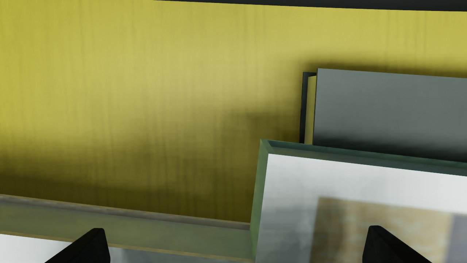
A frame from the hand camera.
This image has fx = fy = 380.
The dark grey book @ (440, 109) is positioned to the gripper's right.
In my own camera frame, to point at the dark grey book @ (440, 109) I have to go up.
